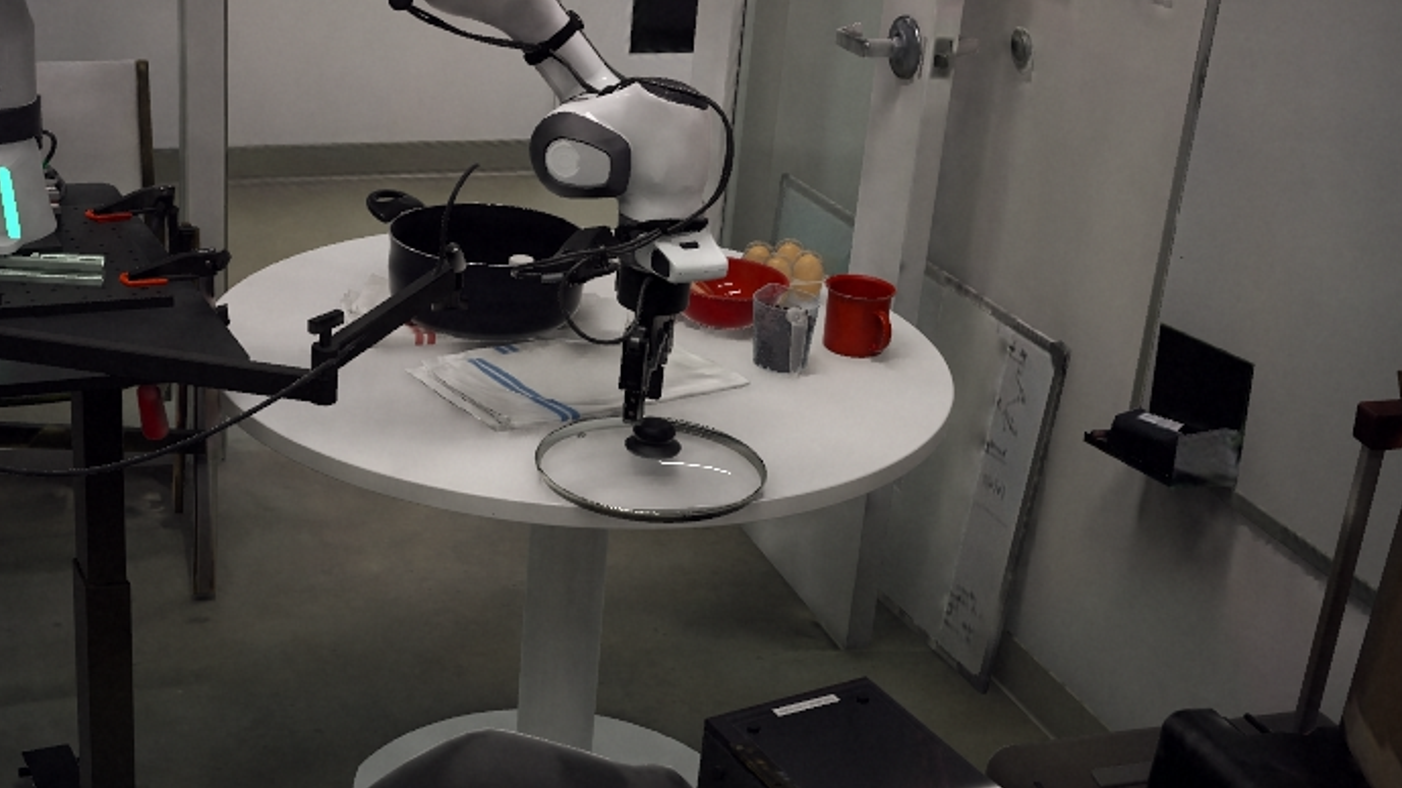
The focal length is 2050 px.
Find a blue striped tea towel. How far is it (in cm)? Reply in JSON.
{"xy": [477, 377], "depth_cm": 234.0}
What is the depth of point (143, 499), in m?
3.56
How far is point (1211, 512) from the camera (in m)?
2.71
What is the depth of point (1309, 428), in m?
2.50
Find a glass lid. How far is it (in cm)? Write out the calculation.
Location: (678, 471)
Endpoints: (537, 469), (767, 469)
Apparent span = 767 - 537 = 230 px
True span ~ 24.4 cm
Distance = focal length * true span / apparent span = 2050 * 24.4 / 230 = 217.5 cm
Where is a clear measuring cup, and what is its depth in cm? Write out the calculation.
Location: (784, 353)
Endpoints: (753, 324), (811, 336)
Apparent span = sqrt((811 - 753)**2 + (336 - 324)**2) = 59 px
True span ~ 7.2 cm
Distance = focal length * true span / apparent span = 2050 * 7.2 / 59 = 250.2 cm
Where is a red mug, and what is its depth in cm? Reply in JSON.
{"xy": [855, 308], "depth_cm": 250.0}
